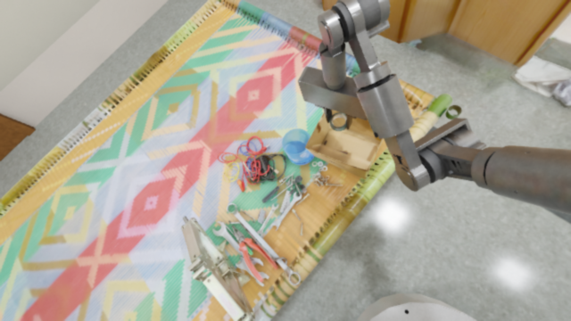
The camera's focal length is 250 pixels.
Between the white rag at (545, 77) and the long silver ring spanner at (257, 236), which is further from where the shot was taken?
white rag

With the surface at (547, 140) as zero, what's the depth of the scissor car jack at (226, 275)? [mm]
-305

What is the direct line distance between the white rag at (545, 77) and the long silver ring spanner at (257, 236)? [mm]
1457

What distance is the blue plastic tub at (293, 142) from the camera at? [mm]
808

